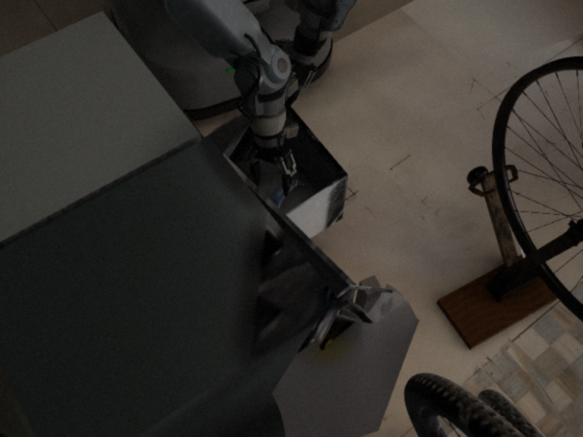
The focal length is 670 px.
From this vantage point, how far off is the mountain bike wheel at column 435, row 392?
1. 1.6 ft
2. 0.8 ft
3. 0.4 ft
4. 3.4 ft
=> 4. 3.4 ft
Is the distance from the camera to the wheel truing stand at column 516, row 289 greater than the distance to the bicycle wheel at column 505, row 108?
1. Yes
2. No
=> 1. Yes
What's the depth of the point at column 288, row 89 in this frame?
1. 1.5 ft
2. 0.8 ft
3. 2.5 ft
4. 4.4 ft
=> 4. 4.4 ft
Work out how far the point at column 334, row 260 is from the camera's viewpoint.
1. 5.7 ft
2. 4.0 ft
=> 1. 5.7 ft
Report the depth value at the point at column 482, row 35.
1. 32.2 ft
2. 15.1 ft
3. 7.1 ft
4. 68.7 ft
=> 3. 7.1 ft
So how far is the wheel truing stand at column 516, row 289 from the bicycle wheel at column 505, row 108?
1. 0.9 ft
2. 1.6 ft
=> 2. 1.6 ft
